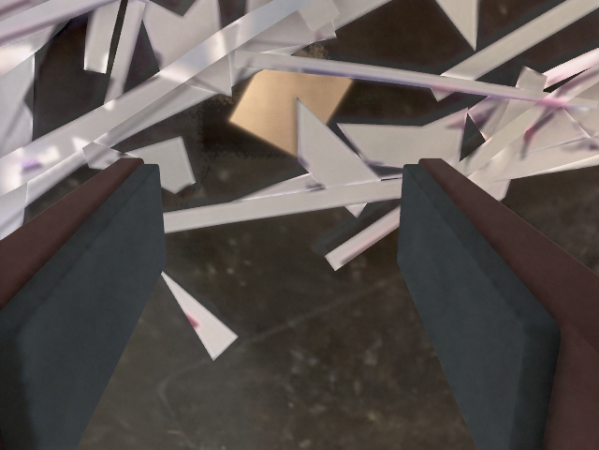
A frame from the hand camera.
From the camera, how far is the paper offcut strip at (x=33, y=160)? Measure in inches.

7.6 inches.

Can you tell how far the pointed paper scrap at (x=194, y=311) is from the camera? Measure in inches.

It's roughly 8.3 inches from the lens.

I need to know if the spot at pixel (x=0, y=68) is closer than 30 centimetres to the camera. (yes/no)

Yes.

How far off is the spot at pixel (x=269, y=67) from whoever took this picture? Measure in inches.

Depth: 7.5 inches.

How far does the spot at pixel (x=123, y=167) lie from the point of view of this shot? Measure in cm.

9.9 centimetres or so.

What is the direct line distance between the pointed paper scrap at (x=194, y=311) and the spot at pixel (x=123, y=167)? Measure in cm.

About 12.0 centimetres, straight-line.

